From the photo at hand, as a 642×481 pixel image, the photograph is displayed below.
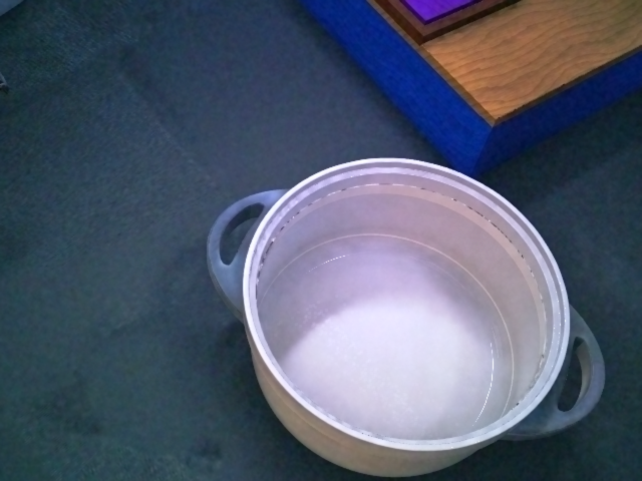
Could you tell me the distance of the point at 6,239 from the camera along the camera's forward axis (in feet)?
1.06

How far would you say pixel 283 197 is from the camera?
27.9 centimetres

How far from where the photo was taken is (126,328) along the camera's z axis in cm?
30.8

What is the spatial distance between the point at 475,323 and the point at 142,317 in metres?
0.14

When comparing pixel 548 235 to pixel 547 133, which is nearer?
pixel 548 235

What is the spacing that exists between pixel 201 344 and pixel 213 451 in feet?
0.14

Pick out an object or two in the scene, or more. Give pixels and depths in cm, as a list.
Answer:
- round cooking pot [383,372]: 30.6 cm

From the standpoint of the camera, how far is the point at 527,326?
295 millimetres

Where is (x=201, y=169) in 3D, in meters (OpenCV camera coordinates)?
(-0.056, -0.033, 0.355)

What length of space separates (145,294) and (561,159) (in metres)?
0.21

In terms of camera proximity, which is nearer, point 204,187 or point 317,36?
point 204,187

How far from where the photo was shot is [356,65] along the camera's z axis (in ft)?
1.32

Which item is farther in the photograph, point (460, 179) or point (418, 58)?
point (418, 58)

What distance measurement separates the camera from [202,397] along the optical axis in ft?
0.97

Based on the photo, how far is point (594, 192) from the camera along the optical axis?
0.37 meters

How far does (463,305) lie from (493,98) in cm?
9.2

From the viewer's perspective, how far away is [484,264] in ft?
1.04

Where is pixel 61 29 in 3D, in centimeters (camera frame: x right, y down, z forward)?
(-13.4, -10.9, 39.4)
